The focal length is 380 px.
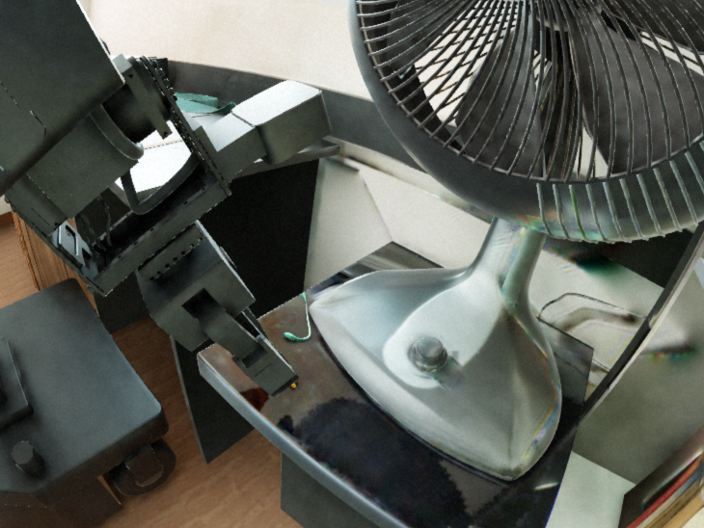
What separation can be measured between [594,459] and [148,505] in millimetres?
953

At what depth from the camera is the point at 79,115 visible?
90mm

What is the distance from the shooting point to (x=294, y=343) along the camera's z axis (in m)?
0.415

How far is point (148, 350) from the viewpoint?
3.598ft

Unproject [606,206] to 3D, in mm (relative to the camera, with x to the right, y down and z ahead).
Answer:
(155, -35, 193)

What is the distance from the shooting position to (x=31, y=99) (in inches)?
2.89

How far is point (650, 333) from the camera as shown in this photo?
387mm

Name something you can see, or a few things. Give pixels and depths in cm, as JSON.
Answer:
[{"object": "desk fan", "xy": [489, 390], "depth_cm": 33.7}, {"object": "dark book", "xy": [636, 496], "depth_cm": 38.5}, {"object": "brown book", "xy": [683, 498], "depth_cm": 27.0}]

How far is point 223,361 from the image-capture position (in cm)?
37.3

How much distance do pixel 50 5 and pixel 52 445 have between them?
0.774 meters

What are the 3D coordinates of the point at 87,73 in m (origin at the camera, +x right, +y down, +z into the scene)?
(-0.080, -0.057, 0.084)

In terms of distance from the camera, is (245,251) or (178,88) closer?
(245,251)

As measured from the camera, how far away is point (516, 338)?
0.380m

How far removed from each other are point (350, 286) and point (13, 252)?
1860mm

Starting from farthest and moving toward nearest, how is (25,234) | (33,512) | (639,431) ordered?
(25,234) > (33,512) > (639,431)

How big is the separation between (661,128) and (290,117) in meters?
0.249

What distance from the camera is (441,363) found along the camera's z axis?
0.350 metres

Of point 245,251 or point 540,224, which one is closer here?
point 540,224
